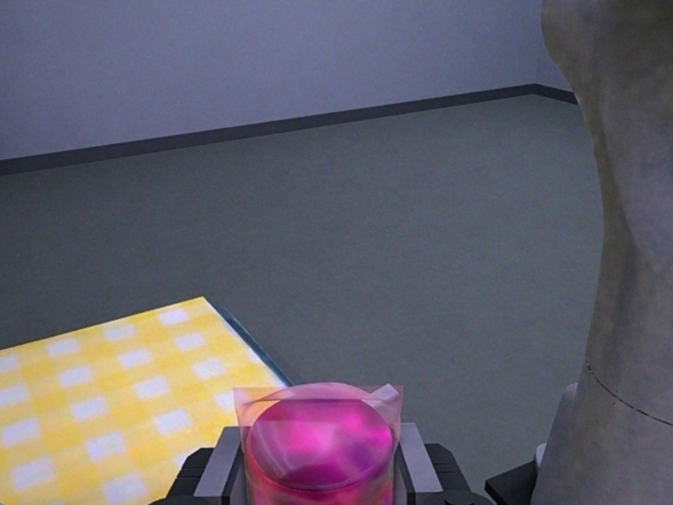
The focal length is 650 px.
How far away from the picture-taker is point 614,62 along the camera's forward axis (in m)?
0.31

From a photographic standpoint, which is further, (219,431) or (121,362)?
(121,362)

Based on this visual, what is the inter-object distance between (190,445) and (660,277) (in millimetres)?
372

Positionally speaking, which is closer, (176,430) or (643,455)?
(643,455)

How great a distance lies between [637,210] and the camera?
31.8 centimetres

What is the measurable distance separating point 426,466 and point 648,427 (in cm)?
26.4

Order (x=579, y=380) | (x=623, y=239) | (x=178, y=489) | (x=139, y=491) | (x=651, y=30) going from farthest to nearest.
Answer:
(x=139, y=491) > (x=579, y=380) > (x=623, y=239) > (x=651, y=30) > (x=178, y=489)

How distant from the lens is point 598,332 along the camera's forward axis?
361mm

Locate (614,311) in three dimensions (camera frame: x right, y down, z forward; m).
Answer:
(0.148, 0.032, 0.343)

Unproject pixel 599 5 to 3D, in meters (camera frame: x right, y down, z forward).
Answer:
(0.127, -0.120, 0.313)

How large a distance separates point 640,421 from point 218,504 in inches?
11.58

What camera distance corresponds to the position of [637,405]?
1.116 ft

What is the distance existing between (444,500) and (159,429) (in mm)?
469

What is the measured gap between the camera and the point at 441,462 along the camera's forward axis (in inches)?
5.39

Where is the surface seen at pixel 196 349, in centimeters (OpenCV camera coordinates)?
(-13.8, 9.6, 64.0)

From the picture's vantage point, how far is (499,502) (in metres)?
0.46

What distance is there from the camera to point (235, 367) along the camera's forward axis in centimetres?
61.3

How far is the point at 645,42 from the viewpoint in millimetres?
295

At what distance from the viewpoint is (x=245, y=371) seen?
0.61m

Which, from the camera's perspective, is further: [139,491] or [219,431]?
[219,431]

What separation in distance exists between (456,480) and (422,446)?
0.40 inches

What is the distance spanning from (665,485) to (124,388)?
17.24 inches

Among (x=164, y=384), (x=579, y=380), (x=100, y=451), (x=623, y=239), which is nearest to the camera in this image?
(x=623, y=239)
